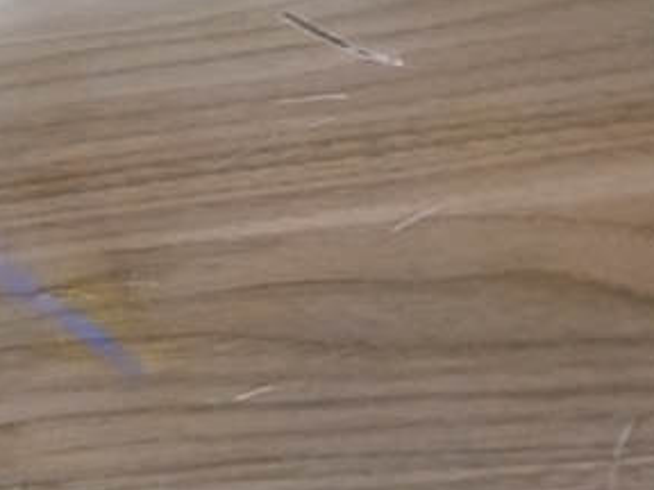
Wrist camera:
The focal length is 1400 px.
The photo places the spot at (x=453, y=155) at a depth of 35.1 cm.
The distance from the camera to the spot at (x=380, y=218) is 34.4 cm.
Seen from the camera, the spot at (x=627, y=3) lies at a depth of 37.0 cm.
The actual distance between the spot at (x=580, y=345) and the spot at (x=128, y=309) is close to 10.8 cm.
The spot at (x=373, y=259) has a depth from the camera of 33.8 cm.
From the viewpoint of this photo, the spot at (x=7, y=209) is 36.0 cm away.
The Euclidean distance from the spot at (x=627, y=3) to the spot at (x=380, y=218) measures 9.2 cm.
